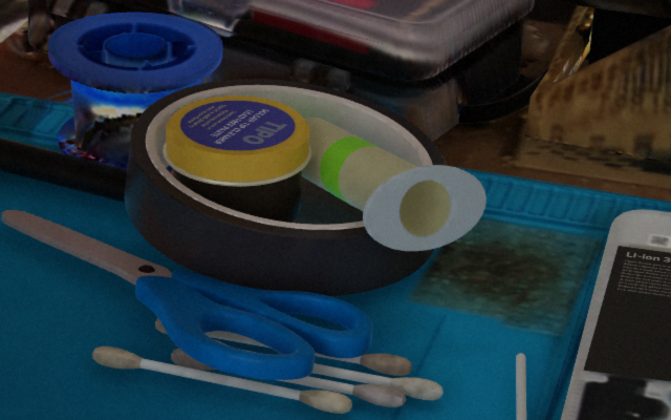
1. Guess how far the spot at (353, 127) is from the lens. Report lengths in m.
0.682 m
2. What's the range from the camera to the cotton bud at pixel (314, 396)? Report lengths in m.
0.572 m
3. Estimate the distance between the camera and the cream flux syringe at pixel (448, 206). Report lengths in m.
0.600 m
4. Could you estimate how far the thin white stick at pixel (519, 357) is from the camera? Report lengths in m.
0.595 m
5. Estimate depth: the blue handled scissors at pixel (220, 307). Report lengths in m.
0.596 m
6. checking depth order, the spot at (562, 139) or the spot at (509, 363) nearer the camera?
the spot at (509, 363)
